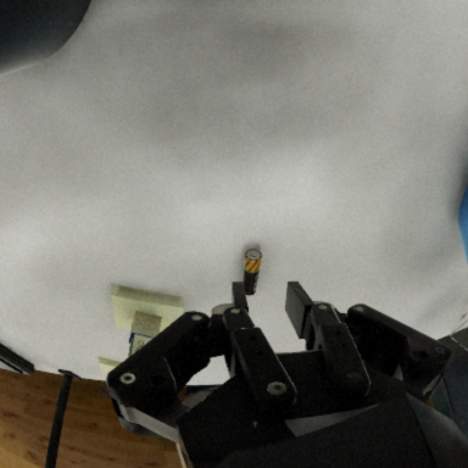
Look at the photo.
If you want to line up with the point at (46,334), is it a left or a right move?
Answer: left
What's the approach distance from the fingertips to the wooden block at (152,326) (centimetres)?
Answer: approx. 8 centimetres
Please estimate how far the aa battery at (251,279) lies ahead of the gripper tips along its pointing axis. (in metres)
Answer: approx. 0.06 metres
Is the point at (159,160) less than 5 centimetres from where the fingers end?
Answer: no
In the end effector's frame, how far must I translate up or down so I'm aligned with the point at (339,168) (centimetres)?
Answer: up by 8 centimetres
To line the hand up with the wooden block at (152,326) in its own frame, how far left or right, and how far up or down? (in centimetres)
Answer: left by 10 centimetres, down by 8 centimetres
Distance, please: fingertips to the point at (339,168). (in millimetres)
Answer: approx. 103 millimetres
